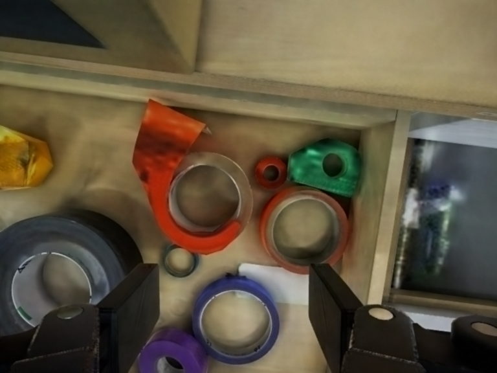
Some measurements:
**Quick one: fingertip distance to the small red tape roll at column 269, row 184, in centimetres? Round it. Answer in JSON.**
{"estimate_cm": 22}

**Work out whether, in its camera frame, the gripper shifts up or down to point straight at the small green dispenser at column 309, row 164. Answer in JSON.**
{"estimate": "up"}

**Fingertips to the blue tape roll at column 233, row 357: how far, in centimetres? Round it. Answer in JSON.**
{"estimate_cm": 27}

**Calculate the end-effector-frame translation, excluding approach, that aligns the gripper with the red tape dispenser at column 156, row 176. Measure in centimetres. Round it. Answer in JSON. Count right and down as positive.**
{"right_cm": -8, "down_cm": -3}

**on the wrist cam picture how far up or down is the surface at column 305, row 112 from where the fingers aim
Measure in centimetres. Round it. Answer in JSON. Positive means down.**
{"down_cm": -9}

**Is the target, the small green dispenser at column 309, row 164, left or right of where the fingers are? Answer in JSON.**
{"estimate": "right"}

